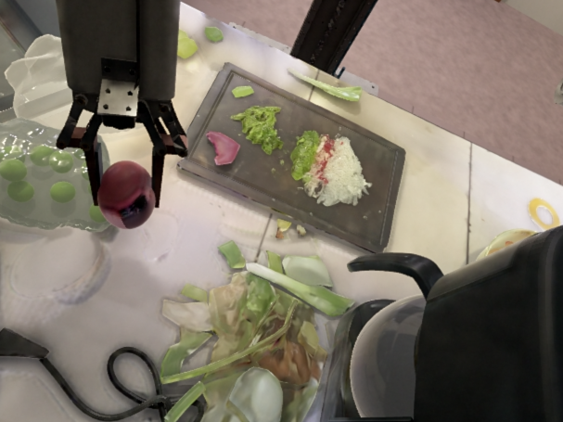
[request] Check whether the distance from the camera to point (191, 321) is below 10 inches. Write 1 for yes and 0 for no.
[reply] 0
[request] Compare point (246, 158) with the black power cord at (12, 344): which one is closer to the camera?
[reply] The black power cord at (12, 344).
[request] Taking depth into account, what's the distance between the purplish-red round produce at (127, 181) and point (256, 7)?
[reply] 76 inches.
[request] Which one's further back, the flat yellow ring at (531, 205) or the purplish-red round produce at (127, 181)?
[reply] The flat yellow ring.
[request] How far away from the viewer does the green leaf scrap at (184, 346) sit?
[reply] 18 inches.
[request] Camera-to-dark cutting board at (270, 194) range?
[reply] 23 inches.
